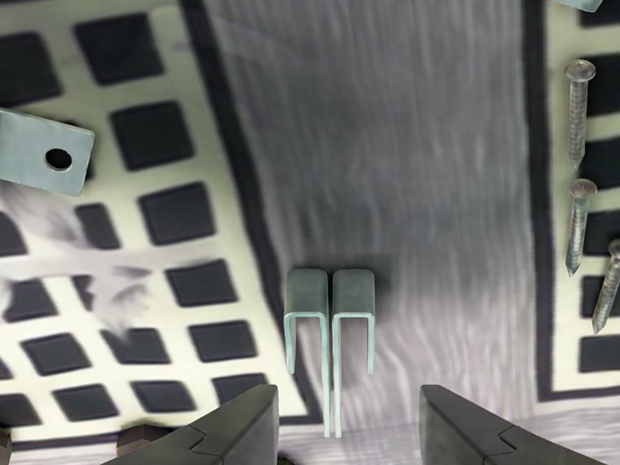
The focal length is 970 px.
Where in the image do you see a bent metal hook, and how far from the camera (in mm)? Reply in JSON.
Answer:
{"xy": [349, 304], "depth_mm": 202}

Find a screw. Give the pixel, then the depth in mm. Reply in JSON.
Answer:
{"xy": [580, 68], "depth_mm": 171}

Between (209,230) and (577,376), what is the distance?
98 millimetres

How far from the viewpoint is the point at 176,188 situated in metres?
0.197

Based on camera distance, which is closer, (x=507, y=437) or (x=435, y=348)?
(x=507, y=437)

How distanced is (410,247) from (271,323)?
0.040m

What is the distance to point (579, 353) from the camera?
229mm

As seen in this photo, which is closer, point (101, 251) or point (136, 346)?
point (101, 251)

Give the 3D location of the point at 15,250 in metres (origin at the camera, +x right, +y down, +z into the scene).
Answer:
(-0.063, 0.004, 0.209)

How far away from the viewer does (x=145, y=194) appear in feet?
0.650

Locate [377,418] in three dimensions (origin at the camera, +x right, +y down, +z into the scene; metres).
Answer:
(0.017, 0.048, 0.249)

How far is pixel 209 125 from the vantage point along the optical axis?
186 millimetres

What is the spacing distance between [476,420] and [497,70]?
0.063 m

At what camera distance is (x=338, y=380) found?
216 mm

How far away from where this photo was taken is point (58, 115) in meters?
0.185

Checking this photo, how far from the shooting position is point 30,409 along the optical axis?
0.813 ft

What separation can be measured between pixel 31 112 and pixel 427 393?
9.2 centimetres

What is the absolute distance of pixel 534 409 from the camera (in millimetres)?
244
